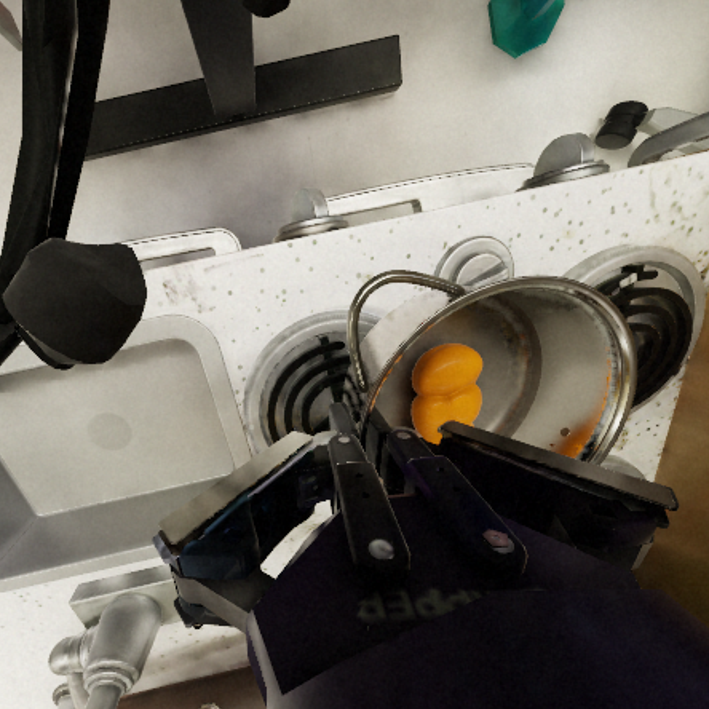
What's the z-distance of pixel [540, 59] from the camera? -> 32.2 in
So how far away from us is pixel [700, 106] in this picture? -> 36.7 in
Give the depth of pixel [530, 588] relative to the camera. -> 2.7 in
